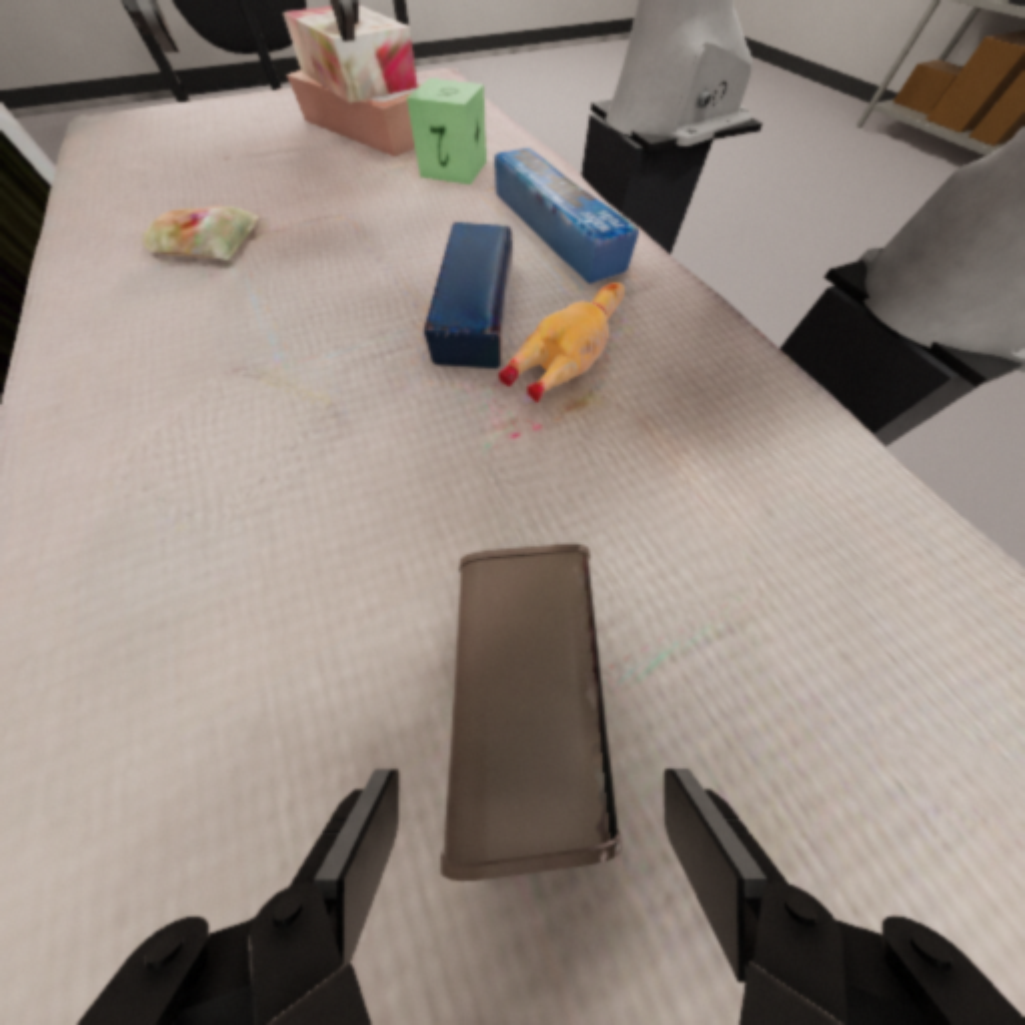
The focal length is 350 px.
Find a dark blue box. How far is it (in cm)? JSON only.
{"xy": [479, 309], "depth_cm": 27.9}
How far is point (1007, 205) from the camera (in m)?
0.26
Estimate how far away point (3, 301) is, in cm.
71.0
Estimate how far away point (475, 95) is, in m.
0.41
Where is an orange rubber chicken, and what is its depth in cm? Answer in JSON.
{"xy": [575, 341], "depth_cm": 26.1}
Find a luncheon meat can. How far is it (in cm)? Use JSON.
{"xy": [533, 703], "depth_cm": 10.8}
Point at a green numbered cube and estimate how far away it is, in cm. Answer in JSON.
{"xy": [439, 139], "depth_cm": 41.9}
